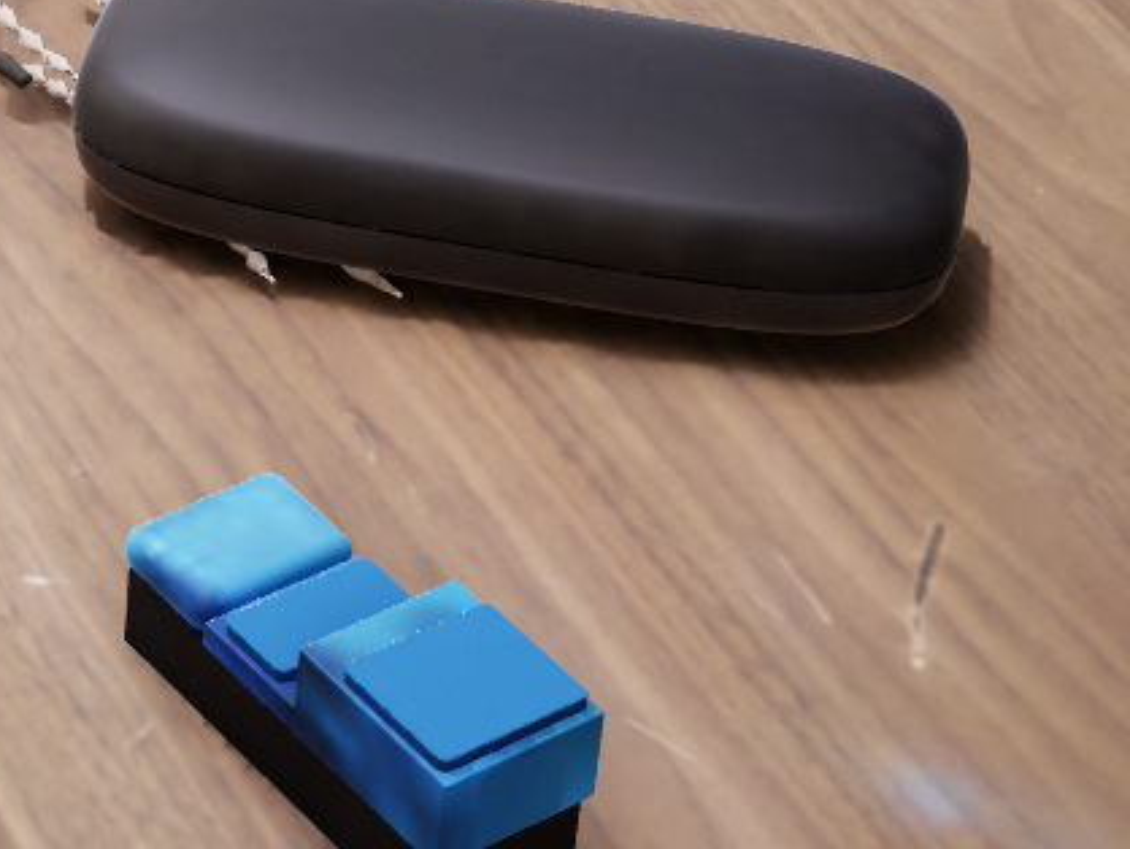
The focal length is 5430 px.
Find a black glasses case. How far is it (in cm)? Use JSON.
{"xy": [455, 144], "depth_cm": 95.5}
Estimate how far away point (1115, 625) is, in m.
0.91
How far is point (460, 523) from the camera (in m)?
0.92
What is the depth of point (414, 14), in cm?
98.4
